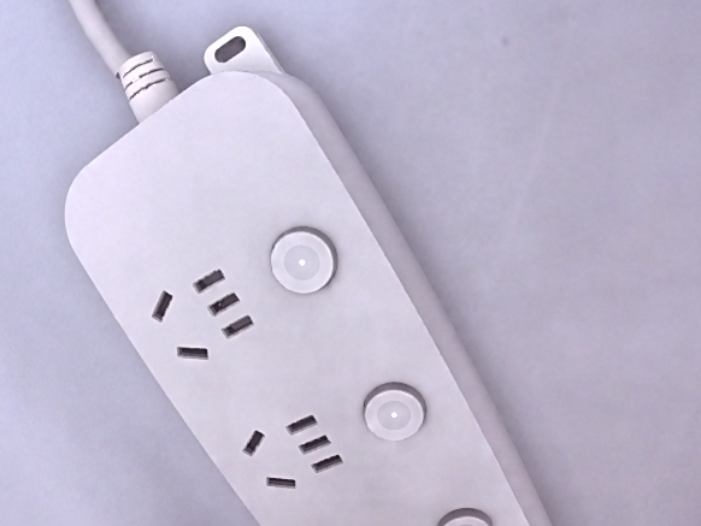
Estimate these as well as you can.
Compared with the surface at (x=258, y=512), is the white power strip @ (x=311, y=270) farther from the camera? No
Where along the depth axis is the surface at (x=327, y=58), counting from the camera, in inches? 5.6 in
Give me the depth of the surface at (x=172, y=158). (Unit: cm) 12.3 cm
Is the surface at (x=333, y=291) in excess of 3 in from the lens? Yes
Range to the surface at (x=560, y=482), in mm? 168 mm
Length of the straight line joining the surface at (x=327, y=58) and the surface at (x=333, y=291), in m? 0.062 m
